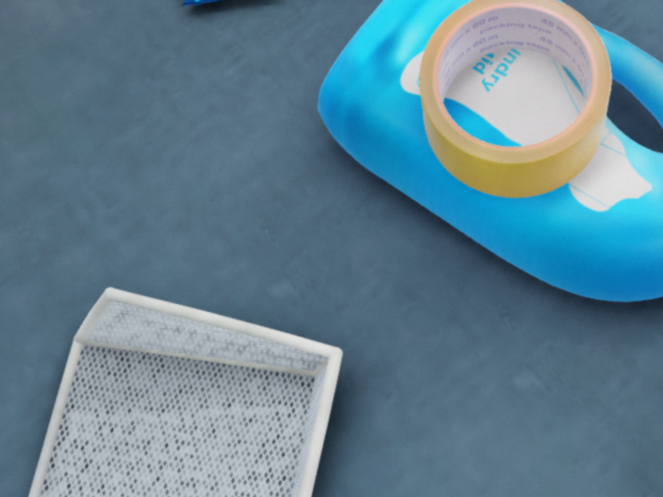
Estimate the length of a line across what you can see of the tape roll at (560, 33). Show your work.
Physical size ≈ 9.4 cm
Opposite edges: (421, 98), (609, 98)
Size in pixels = 609 − 421 = 188 px
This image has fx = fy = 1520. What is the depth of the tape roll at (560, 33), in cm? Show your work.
Depth = focal length × physical size / size in pixels = 1520 × 9.4 / 188 = 76.0 cm
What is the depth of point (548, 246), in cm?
79.1
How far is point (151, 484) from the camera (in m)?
0.82
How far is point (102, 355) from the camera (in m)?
0.85
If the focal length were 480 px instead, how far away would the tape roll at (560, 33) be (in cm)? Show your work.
Depth = focal length × physical size / size in pixels = 480 × 9.4 / 188 = 24.0 cm
